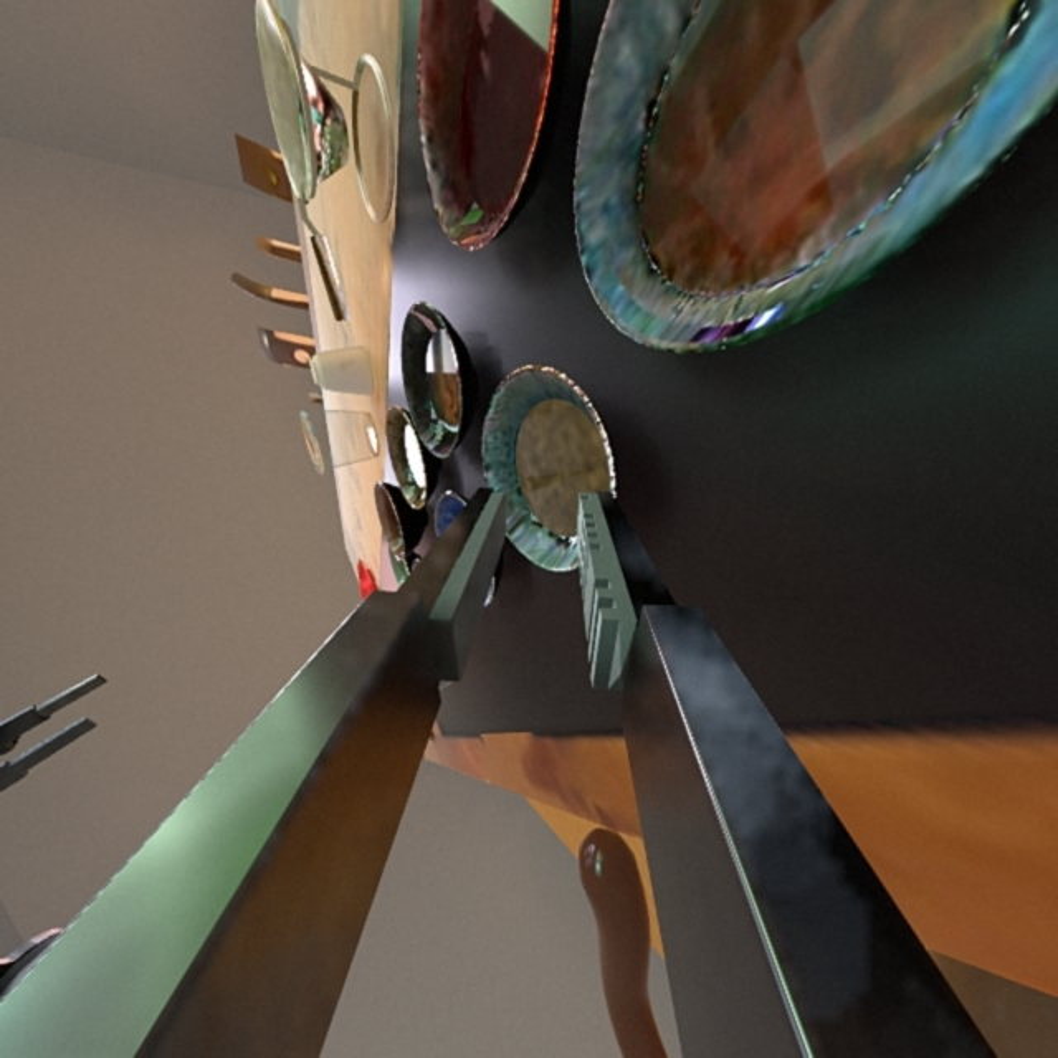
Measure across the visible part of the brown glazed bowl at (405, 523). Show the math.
Real span ≈ 6.8 cm
Edge pixels: (392, 484), (414, 550)
Span in pixels = √((414 - 392)² + (550 - 484)²) = 70 px
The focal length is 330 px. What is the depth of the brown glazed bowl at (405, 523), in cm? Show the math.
Depth = focal length · real span / span in pixels = 330 · 6.8 / 70 = 32.1 cm
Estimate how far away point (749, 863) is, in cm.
1.7
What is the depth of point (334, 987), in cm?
2.3
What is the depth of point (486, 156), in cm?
12.6
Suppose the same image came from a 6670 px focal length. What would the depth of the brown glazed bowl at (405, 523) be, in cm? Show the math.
Depth = focal length · real span / span in pixels = 6670 · 6.8 / 70 = 647.9 cm
